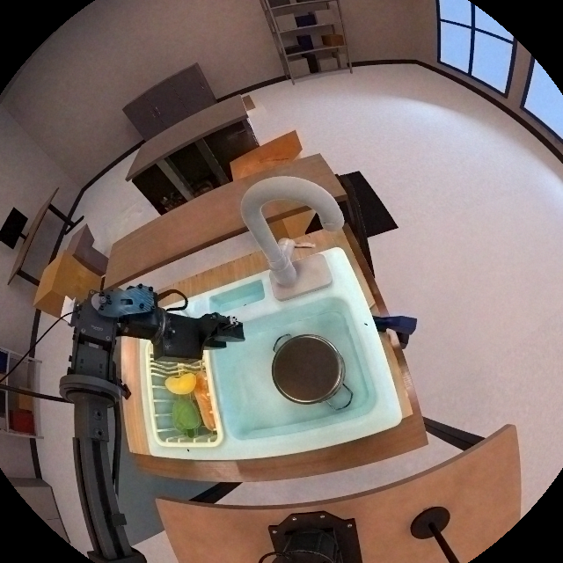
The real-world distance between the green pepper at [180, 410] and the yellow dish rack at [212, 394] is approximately 7cm.
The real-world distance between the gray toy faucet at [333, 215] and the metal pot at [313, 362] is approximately 18cm.
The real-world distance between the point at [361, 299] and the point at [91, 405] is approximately 31cm.
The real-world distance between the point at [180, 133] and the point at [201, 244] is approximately 111cm.
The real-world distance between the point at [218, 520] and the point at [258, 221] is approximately 55cm.
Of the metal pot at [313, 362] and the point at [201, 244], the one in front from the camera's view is the metal pot at [313, 362].
